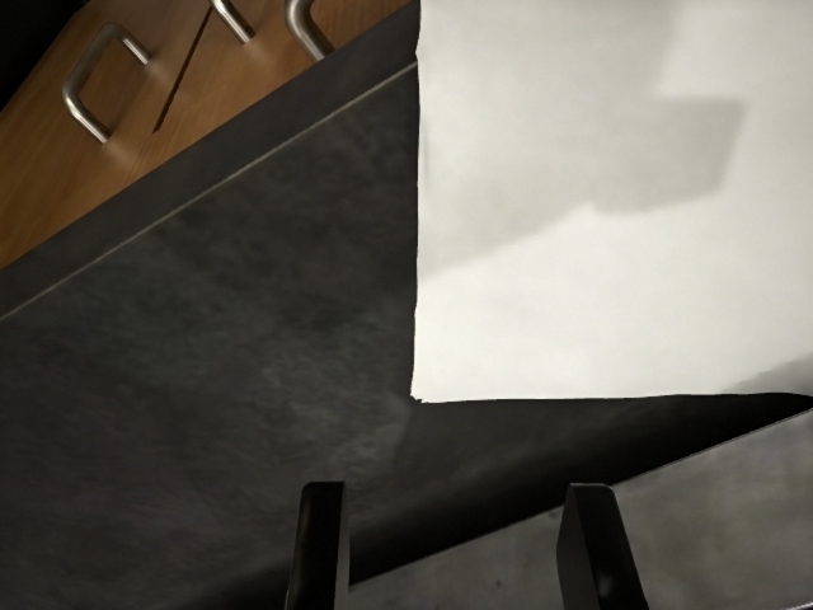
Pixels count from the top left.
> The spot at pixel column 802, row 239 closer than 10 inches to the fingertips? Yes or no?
yes
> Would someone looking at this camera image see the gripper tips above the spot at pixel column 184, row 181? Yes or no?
No.
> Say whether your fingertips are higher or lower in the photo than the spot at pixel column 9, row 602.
The fingertips are higher in the photo.
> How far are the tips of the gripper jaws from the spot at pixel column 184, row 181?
5.5 inches.
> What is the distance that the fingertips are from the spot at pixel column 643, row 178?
Around 4.4 inches, I'd say.
